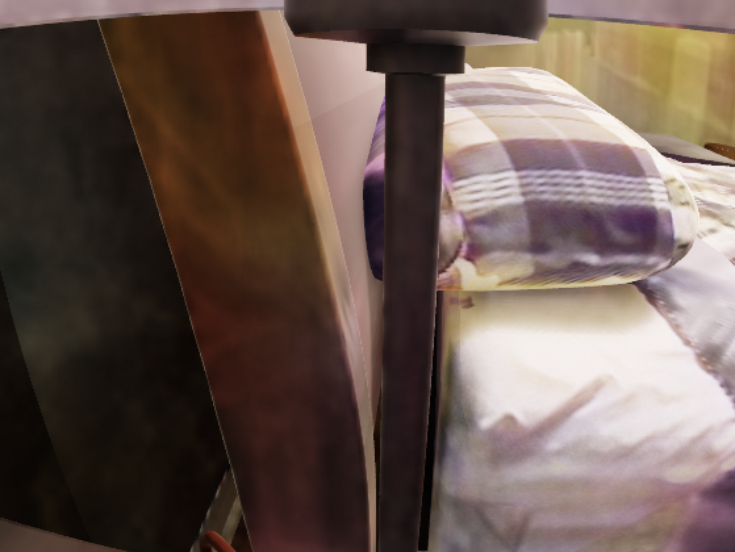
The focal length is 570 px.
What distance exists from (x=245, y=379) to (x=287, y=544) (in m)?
0.151

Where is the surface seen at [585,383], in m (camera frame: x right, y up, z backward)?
(0.181, -0.087, -0.441)

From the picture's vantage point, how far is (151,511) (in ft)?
2.468

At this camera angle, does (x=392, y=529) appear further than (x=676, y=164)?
No

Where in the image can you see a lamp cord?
(208,547)

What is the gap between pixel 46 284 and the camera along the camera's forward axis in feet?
1.717

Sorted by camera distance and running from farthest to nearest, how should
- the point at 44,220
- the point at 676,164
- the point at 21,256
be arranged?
the point at 676,164 > the point at 44,220 > the point at 21,256

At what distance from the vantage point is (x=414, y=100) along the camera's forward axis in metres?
0.086

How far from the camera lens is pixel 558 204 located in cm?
52.4

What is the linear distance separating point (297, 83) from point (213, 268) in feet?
0.383

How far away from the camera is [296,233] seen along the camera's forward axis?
30.2 centimetres

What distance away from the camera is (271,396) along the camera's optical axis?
342 mm

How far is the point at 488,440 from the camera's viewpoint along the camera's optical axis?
407mm

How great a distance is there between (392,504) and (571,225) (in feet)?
1.496

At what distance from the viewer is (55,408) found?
535 millimetres

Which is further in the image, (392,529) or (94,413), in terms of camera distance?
(94,413)

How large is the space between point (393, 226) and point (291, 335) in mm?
239

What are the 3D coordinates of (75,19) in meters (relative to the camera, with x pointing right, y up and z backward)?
(-0.095, 0.086, -0.157)
